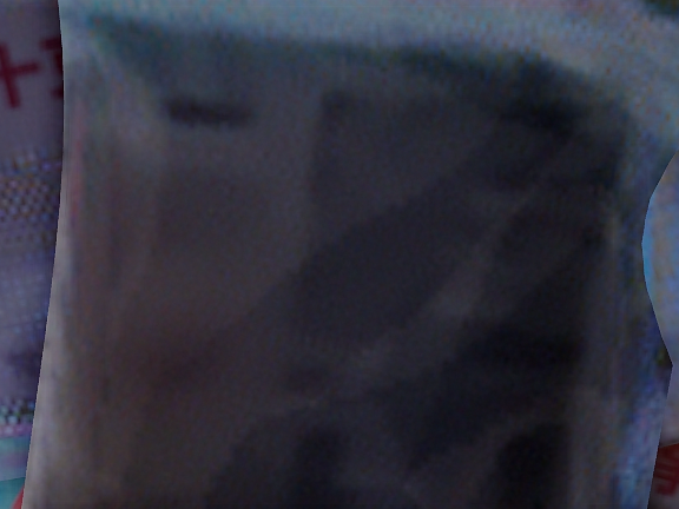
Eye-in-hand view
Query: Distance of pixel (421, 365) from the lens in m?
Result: Approximately 0.136 m.
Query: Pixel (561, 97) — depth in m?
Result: Approximately 0.135 m.
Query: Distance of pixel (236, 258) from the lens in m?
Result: Approximately 0.133 m.
